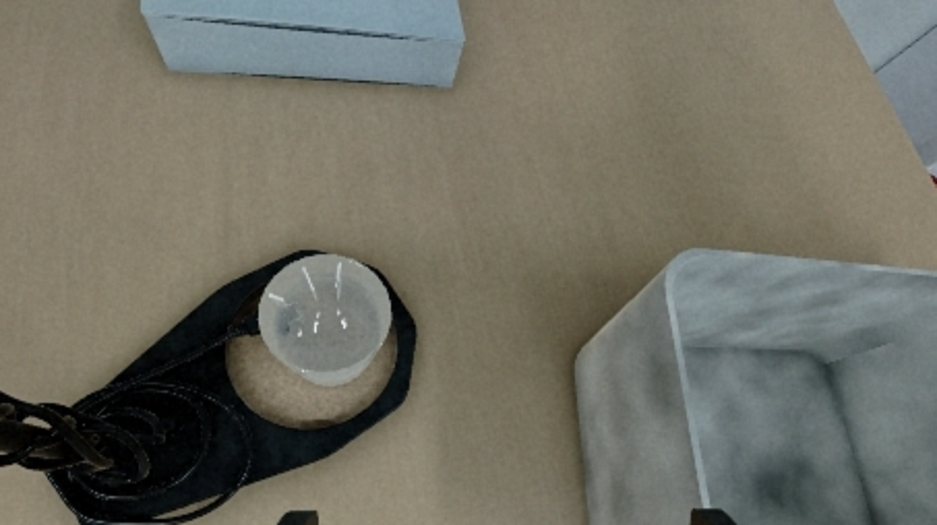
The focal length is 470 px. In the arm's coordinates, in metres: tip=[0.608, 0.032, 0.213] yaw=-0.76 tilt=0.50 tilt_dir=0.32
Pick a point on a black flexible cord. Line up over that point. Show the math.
Black flexible cord: at (7, 406)
Where the gripper would land: (407, 488)
Gap right in the image ≈ -0.159 m
Gap up in the image ≈ 0.034 m
Image right, in the arm's axes = (cos(yaw), sin(yaw)) = (cos(-0.76), sin(-0.76)) = (0.725, -0.689)
Image up, in the arm's axes = (-sin(yaw), cos(yaw)) = (0.689, 0.725)
Move = gap right × image right + gap up × image up = -0.159 × (0.725, -0.689) + 0.034 × (0.689, 0.725) = (-0.092, 0.134) m
Target = tip + move = (0.608, 0.032) + (-0.092, 0.134) = (0.516, 0.166) m
Distance to move = √((-0.092)² + 0.134²) = 0.163 m
Lined up before the move (within 0.02 m)? 0.163 ≥ 0.02, so no
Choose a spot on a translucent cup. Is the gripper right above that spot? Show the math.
Translucent cup: at (331, 290)
Where the gripper would land: (407, 488)
Gap right in the image ≈ -0.062 m
Gap up in the image ≈ 0.130 m
Image right, in the arm's axes = (cos(yaw), sin(yaw)) = (cos(-0.76), sin(-0.76)) = (0.725, -0.689)
Image up, in the arm's axes = (-sin(yaw), cos(yaw)) = (0.689, 0.725)
Move = gap right × image right + gap up × image up = -0.062 × (0.725, -0.689) + 0.130 × (0.689, 0.725) = (0.045, 0.137) m
Target = tip + move = (0.608, 0.032) + (0.045, 0.137) = (0.653, 0.169) m
Distance to move = √(0.045² + 0.137²) = 0.144 m
Lined up (within 0.02 m)? 0.144 ≥ 0.02, so no
